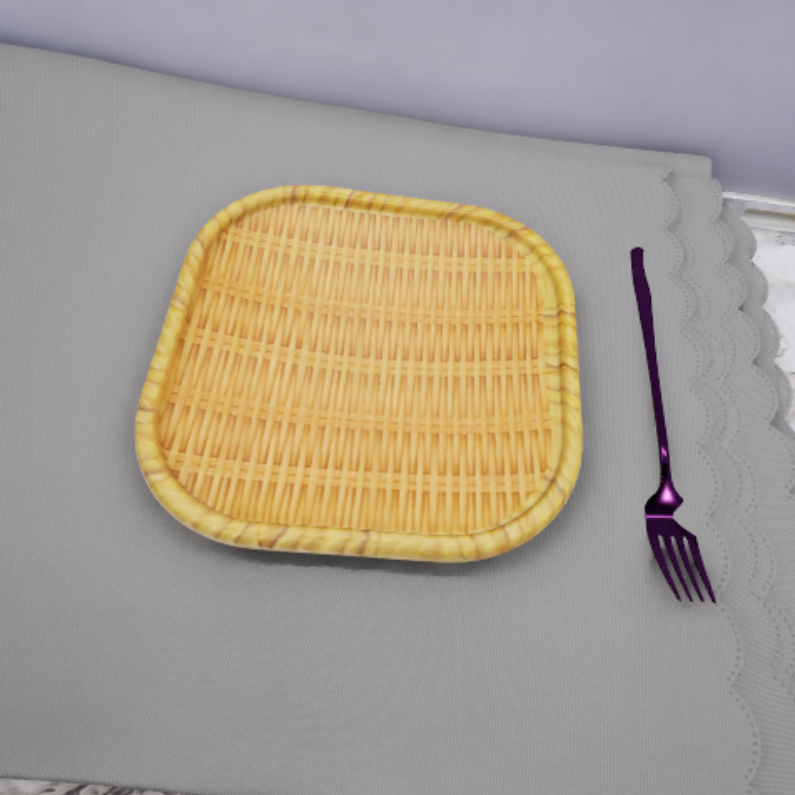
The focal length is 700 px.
The 3D distance between the orange woven square plate at <334, 388> and the purple fork at <658, 521> comes to 17cm.
The breadth of the orange woven square plate is about 20cm.
